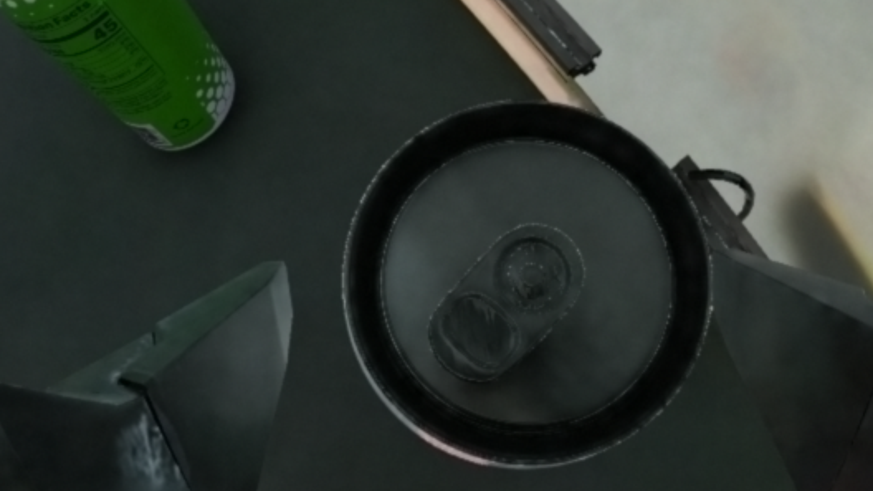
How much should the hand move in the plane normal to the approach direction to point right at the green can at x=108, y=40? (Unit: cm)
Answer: Left: 12.1 centimeters / up: 4.2 centimeters
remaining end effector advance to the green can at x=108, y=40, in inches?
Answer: 3.3 inches
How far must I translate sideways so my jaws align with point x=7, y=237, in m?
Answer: Left: 0.234 meters
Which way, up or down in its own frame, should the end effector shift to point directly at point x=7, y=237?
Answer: Down
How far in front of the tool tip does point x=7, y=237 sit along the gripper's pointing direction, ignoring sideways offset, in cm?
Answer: 13.1 centimeters
